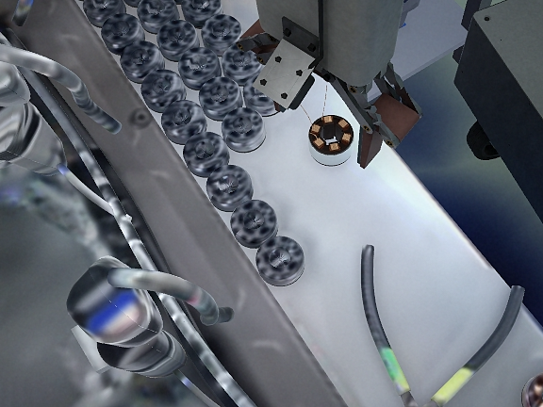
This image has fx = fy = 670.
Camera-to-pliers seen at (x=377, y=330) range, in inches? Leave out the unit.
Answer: 18.5
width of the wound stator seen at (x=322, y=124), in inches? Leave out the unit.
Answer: 1.4
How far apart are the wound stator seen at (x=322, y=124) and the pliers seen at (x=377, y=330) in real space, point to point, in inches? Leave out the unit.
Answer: 6.5
